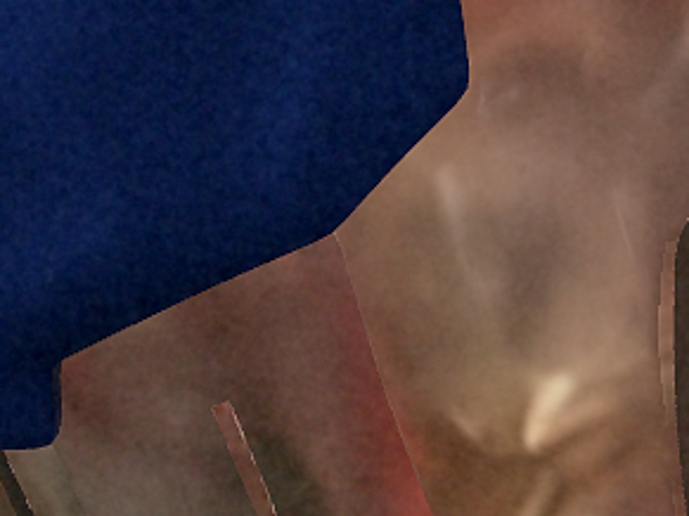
Input: Distance of the point at 15,443 from the lens?
Output: 199 mm
Input: What's the camera depth reading for the point at 285,181?
Output: 183 mm
Input: Quick one: depth of the point at 67,313?
Output: 187 mm
Input: How far away does the point at 282,60 sit from the point where this was shot?
Output: 179 mm
Input: How far back from the lens is the point at 48,382?
Output: 197 mm
Input: So how far away from us is the point at 332,74 in this picture?
Output: 180 mm
Input: is the point at 112,304 closer than 100 mm to the camera
(yes/no)
Output: no
Input: distance the point at 285,181 and the point at 112,304
Output: 20 mm
